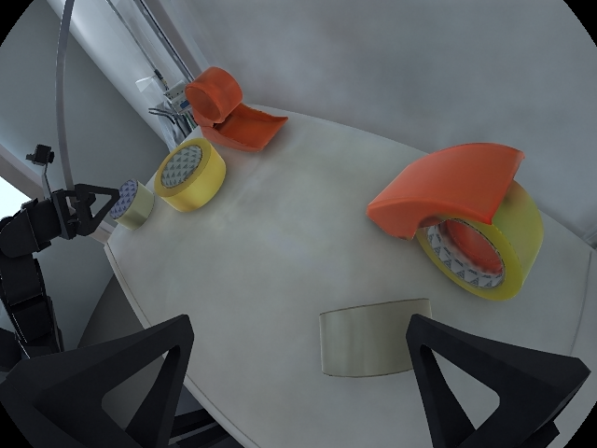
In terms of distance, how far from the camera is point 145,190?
359 millimetres

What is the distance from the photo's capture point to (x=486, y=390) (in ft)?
0.453

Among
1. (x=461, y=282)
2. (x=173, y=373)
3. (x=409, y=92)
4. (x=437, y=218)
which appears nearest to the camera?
(x=173, y=373)

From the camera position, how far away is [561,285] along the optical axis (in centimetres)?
14.6

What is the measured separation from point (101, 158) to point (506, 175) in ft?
6.387

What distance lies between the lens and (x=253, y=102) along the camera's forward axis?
1.510 feet

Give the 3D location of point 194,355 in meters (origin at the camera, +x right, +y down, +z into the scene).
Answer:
(-0.123, 0.154, 0.234)

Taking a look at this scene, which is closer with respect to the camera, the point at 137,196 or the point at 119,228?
the point at 137,196

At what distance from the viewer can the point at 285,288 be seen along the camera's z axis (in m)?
0.244

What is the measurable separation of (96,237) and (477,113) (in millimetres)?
636

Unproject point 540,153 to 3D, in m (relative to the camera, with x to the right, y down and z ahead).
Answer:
(0.267, -0.078, 0.158)

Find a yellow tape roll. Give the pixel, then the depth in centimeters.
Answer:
(509, 243), 10.3 centimeters

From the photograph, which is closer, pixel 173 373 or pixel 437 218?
pixel 173 373

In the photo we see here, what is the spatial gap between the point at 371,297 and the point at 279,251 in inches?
4.39

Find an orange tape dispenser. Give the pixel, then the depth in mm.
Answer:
(429,186), 143 mm

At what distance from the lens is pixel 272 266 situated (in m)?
0.259

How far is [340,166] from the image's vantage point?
29.4 cm

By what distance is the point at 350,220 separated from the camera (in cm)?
25.8

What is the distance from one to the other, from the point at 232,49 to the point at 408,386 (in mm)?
535
